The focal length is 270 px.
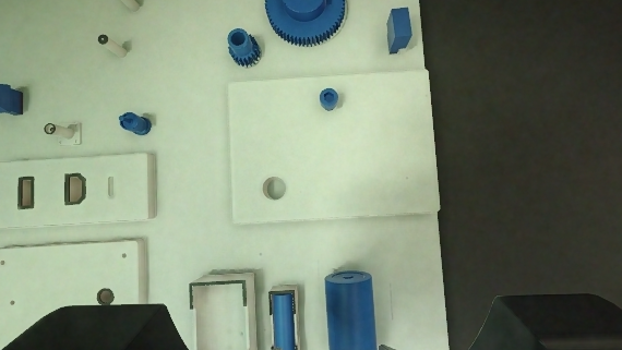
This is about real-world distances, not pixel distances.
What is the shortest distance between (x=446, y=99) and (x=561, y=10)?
12.2cm

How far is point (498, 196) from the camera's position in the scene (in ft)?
0.676

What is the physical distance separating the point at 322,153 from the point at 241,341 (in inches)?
5.93

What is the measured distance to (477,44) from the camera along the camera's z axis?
22.1 cm

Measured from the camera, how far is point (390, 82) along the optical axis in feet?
0.662

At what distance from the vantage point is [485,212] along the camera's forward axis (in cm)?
20.6

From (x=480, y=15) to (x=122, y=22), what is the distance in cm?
29.3

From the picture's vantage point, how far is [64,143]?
0.231 m

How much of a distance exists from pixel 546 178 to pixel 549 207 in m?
0.023

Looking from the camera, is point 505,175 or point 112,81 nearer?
point 505,175

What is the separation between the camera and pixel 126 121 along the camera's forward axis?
21.1 cm

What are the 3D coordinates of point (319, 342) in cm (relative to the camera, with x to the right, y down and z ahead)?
(0.8, 12.5, 19.9)

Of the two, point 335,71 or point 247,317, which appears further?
point 335,71

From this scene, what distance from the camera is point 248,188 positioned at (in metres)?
0.203

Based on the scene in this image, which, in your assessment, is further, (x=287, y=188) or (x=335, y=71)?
(x=335, y=71)

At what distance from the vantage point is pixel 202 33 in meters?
0.233

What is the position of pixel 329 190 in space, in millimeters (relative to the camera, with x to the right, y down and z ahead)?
(15, 12, 197)
